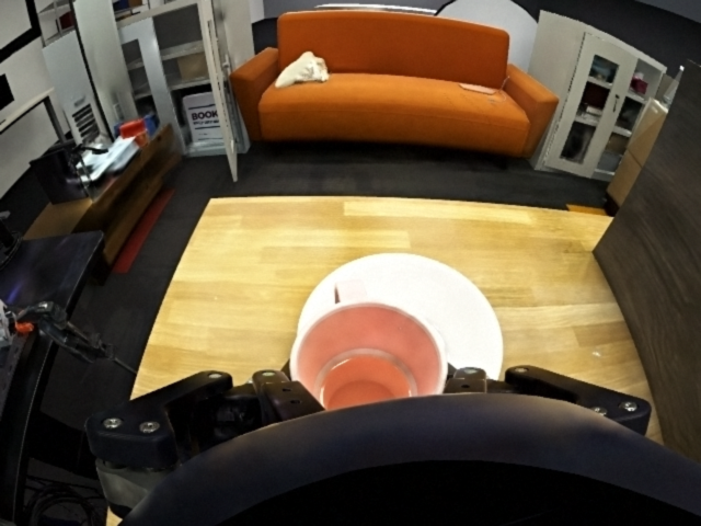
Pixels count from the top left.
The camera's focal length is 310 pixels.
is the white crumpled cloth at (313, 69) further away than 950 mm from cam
yes
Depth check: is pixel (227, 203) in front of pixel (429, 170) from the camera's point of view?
yes
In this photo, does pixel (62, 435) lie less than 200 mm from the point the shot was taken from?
no
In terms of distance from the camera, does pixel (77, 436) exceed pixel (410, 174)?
no
